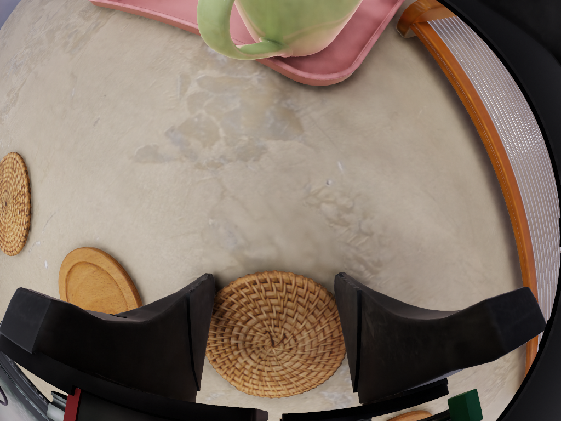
Question: At what distance from the camera does point (x=450, y=377) appear in centimeters?
Answer: Measured from the camera, point (x=450, y=377) is 15.5 centimeters away.

Question: the depth at point (x=16, y=148) in centimeters?
Answer: The camera is separated from point (x=16, y=148) by 14.3 centimeters.

Question: Quick sanity check: point (x=275, y=395) more than 20 centimeters out from the camera?
Answer: no

Question: Tell me the distance between point (x=348, y=40) and point (x=75, y=216). I need it in centimeters.
Answer: Point (x=75, y=216) lies at a distance from point (x=348, y=40) of about 24.7 centimeters.

Question: I need to know: is point (x=348, y=40) over 10 centimeters from the camera?
Answer: yes

